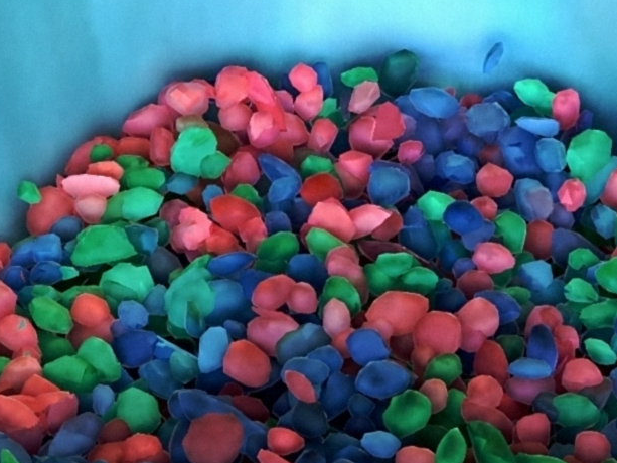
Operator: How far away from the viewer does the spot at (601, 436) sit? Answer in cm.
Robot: 31.3 centimetres.
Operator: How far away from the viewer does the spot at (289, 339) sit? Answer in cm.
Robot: 32.3 centimetres.
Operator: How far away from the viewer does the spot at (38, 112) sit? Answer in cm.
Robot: 34.9 centimetres.
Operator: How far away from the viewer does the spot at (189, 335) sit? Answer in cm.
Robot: 33.7 centimetres.
